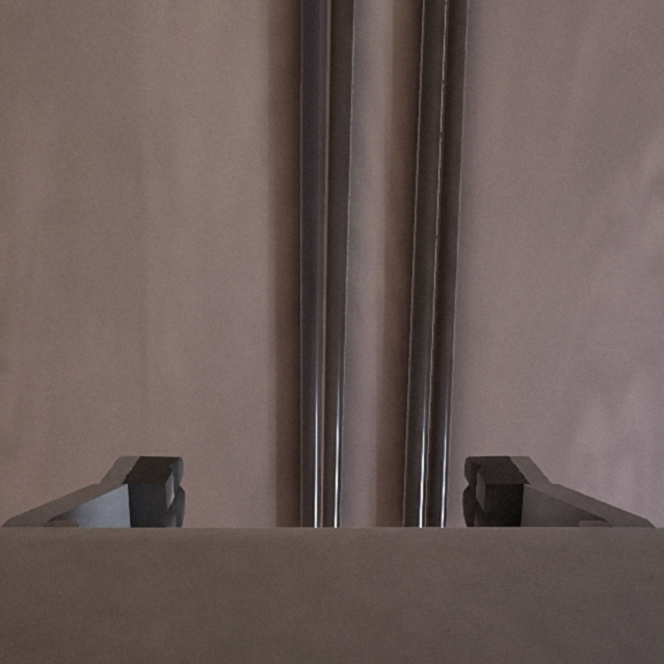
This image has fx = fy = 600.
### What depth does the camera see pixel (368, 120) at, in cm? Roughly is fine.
25 cm

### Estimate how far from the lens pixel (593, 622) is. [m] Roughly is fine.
0.08 m

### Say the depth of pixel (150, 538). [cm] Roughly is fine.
9 cm

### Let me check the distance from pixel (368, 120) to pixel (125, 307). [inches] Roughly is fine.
5 in

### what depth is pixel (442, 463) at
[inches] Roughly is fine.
11 in

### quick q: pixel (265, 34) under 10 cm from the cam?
no

